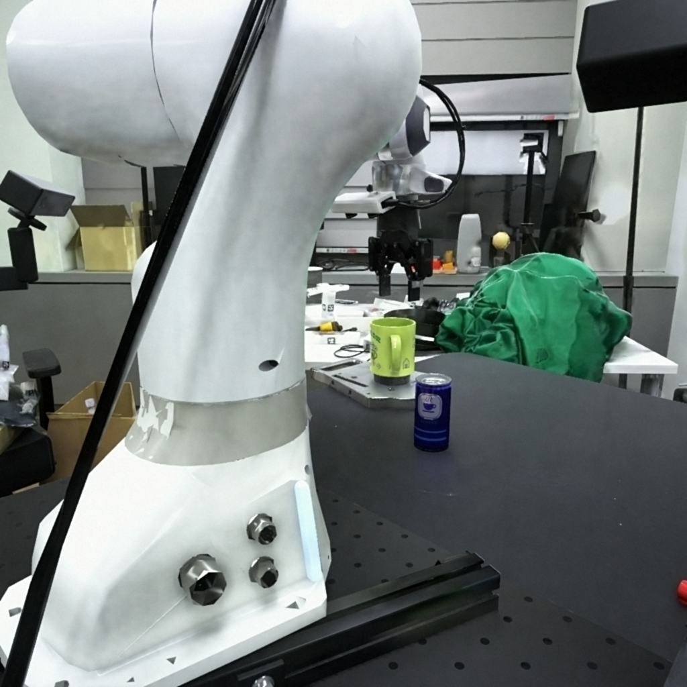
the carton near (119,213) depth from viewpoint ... 255 centimeters.
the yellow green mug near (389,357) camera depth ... 104 centimeters.
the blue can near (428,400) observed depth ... 81 centimeters.
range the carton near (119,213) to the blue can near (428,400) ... 218 centimeters.
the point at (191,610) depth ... 33 centimeters.
